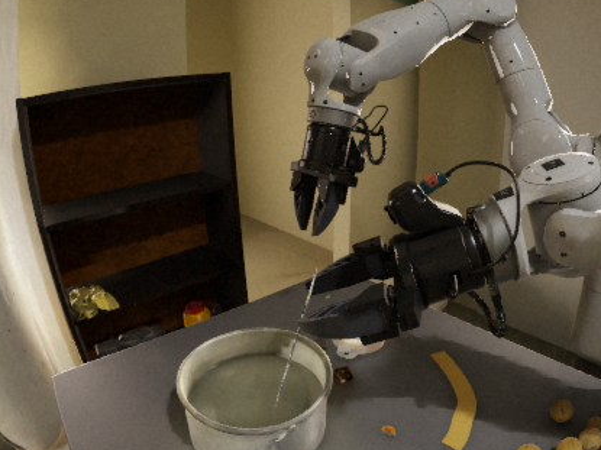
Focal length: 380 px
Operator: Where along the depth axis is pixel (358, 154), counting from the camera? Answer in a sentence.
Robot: Pixel (358, 154) lies at roughly 0.593 m from the camera.
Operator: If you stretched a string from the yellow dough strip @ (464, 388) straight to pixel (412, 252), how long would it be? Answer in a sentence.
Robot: Measured in 3D, the distance from the yellow dough strip @ (464, 388) to pixel (412, 252) is 0.303 m.
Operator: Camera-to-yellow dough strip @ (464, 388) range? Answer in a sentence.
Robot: The yellow dough strip @ (464, 388) sits 0.476 m from the camera.
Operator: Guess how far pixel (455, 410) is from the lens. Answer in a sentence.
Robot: The camera's distance to pixel (455, 410) comes out to 0.441 m.
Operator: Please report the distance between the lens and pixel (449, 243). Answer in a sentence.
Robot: The camera's distance to pixel (449, 243) comes out to 0.296 m.
